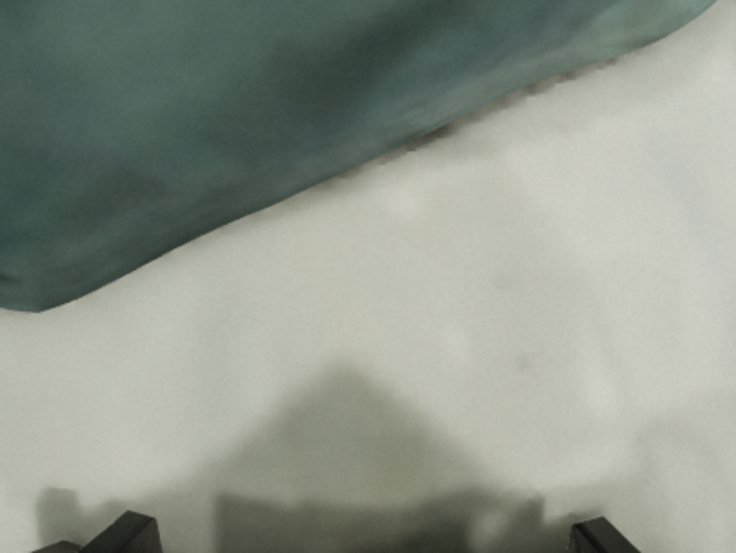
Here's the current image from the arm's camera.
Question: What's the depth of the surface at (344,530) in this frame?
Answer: 3.9 in

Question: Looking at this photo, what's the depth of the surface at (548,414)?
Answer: 4.2 in

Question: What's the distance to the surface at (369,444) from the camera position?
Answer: 4.0 in

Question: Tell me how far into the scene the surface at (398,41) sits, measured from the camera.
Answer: 2.6 in

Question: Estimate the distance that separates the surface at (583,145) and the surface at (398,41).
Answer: 3.1 in

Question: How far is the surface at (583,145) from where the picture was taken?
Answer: 4.7 in

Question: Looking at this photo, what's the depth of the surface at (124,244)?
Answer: 3.8 in

